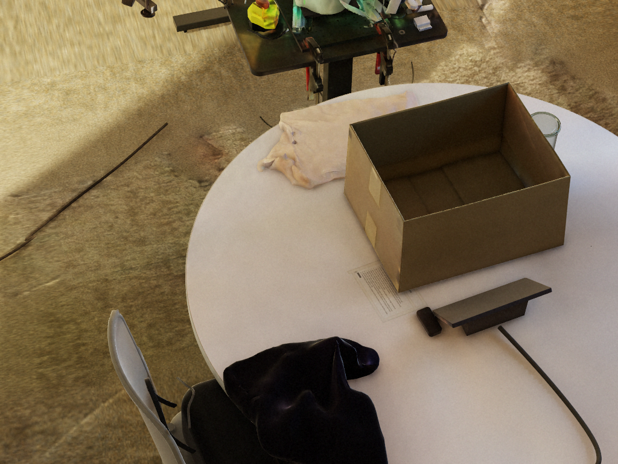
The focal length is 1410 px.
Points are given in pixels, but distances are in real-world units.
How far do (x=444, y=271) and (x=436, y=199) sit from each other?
0.278 metres

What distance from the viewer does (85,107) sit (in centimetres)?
504.2

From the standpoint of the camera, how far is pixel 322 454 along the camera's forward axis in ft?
10.448

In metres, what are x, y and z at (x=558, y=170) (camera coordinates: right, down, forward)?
(0.631, -0.155, 3.568)

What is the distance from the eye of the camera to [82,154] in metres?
4.889

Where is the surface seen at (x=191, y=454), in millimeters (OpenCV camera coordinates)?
(-294, 552, 3510)

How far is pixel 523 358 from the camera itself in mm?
3472

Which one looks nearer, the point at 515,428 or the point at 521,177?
the point at 515,428

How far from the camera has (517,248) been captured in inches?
143.57

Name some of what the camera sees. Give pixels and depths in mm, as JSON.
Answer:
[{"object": "yellow block", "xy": [265, 16], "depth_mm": 4171}, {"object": "black jacket", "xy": [326, 418], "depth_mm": 3194}, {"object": "dark flat-topped block", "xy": [505, 298], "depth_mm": 3500}, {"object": "brown cardboard box", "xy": [460, 209], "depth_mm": 3445}, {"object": "small black block", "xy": [428, 315], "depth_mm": 3536}]

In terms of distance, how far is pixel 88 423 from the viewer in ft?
13.686

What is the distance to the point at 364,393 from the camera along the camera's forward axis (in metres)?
3.268

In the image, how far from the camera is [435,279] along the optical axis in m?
3.605

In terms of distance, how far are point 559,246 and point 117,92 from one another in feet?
6.585

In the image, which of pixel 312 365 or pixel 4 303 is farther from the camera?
pixel 4 303

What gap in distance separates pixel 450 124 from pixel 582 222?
1.438ft

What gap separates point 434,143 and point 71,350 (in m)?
1.348
